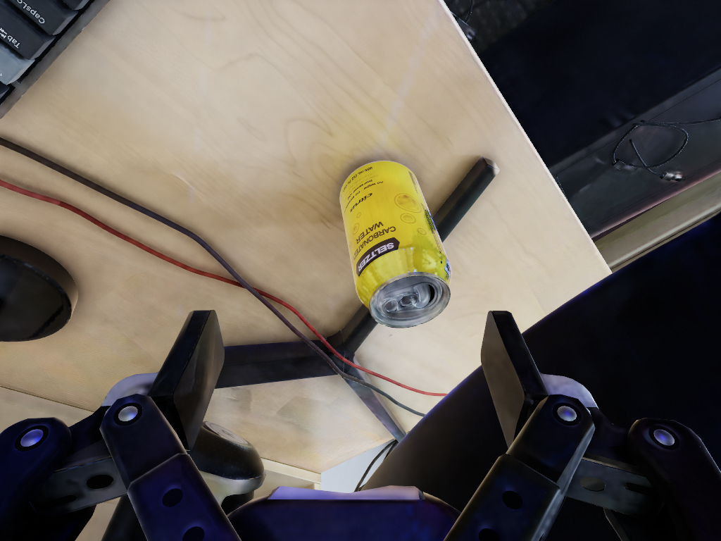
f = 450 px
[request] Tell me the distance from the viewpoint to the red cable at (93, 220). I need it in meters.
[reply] 0.353 meters
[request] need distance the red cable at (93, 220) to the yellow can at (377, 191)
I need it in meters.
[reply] 0.226 meters
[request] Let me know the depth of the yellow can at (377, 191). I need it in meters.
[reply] 0.319 meters
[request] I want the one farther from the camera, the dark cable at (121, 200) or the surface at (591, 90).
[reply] the surface at (591, 90)
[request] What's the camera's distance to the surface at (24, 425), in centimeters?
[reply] 9.8 centimeters
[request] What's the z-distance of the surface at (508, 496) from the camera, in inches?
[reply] 3.2 inches
